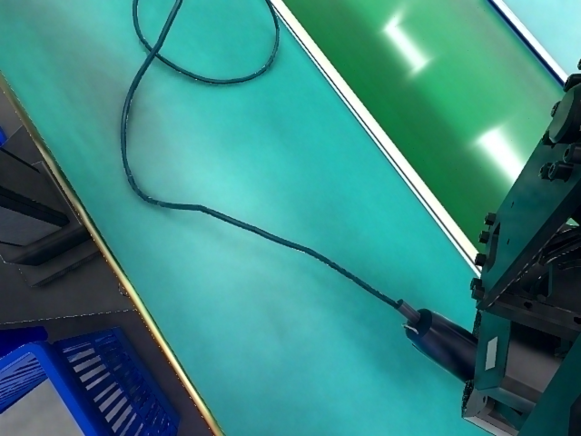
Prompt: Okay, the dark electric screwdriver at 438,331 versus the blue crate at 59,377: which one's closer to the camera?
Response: dark electric screwdriver

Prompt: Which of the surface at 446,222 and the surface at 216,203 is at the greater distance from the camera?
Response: surface at 446,222

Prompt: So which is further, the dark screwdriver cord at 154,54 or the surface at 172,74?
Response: surface at 172,74

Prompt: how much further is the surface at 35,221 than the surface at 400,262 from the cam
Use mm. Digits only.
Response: 115

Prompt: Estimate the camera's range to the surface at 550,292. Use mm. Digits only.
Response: 91

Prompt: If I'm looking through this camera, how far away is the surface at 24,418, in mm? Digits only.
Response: 608

